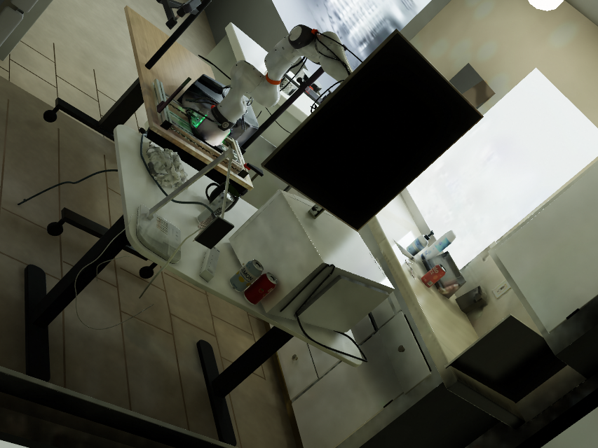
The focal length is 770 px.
Please report the distance between the lens and the white bottle at pixel (446, 236). I need it in metres. Digits only.
4.17
Is the distance from the camera to the white cloth at pixel (159, 166) smaller than the distance from the camera to the red soda can at pixel (431, 278)? Yes or no?
yes
I need the actual distance from the surface at (27, 383) to the red soda can at pixel (431, 278), not the on-screen one. I need it in metres. Digits only.
2.03
Under 5 m from the camera, the pale blue can at pixel (242, 283)? Yes or no?
yes
What's the distance to the white microwave at pixel (341, 301) from the camera position (metres)? Digits only.
2.95
